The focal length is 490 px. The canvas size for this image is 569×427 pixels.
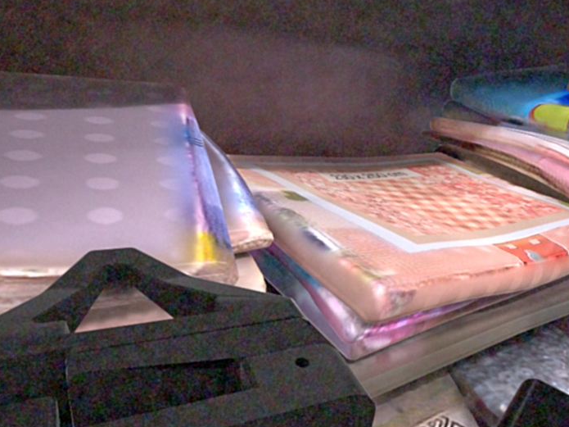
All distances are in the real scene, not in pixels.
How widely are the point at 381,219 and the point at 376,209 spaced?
35 mm

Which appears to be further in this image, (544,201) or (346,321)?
(544,201)

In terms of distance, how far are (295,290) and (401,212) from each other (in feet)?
0.463

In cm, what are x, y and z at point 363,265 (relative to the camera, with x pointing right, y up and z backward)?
(4.8, -3.1, -28.6)

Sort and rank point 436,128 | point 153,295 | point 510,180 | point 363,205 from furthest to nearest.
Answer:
1. point 436,128
2. point 510,180
3. point 363,205
4. point 153,295

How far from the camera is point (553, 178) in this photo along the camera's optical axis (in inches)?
20.32

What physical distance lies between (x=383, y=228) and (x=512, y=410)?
24.2 centimetres

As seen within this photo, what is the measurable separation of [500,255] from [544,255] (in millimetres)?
53

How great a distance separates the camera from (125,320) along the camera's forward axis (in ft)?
0.717

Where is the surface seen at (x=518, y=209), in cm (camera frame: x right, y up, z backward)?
(23.2, 0.4, -46.6)

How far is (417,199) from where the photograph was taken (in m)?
0.473

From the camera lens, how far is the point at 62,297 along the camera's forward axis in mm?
117

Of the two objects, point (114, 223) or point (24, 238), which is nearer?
point (24, 238)

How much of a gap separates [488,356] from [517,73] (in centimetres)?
36.5

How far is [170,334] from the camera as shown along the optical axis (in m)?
0.090

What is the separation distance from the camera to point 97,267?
141 millimetres

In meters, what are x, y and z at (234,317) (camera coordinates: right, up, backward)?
(-0.010, -0.021, -0.096)

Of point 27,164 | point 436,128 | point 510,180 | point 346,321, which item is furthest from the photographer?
point 436,128

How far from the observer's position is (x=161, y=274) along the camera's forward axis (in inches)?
5.40

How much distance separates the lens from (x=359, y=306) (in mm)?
275

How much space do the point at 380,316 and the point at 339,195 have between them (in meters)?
0.181

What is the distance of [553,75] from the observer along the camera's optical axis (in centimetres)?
58.8

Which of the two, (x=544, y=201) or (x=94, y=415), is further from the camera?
(x=544, y=201)
